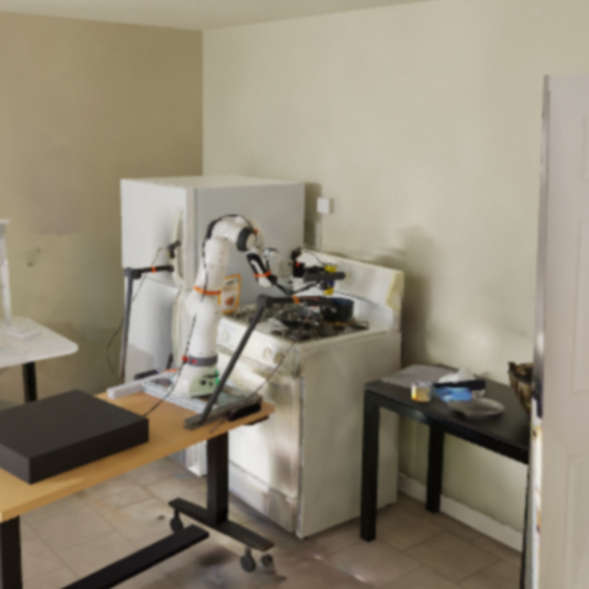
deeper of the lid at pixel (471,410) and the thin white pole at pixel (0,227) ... The thin white pole
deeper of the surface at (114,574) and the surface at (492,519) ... The surface at (492,519)
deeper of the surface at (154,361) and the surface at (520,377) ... The surface at (154,361)
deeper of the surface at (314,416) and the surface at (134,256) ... The surface at (134,256)
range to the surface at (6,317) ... 14 feet
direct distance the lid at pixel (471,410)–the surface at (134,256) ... 7 feet
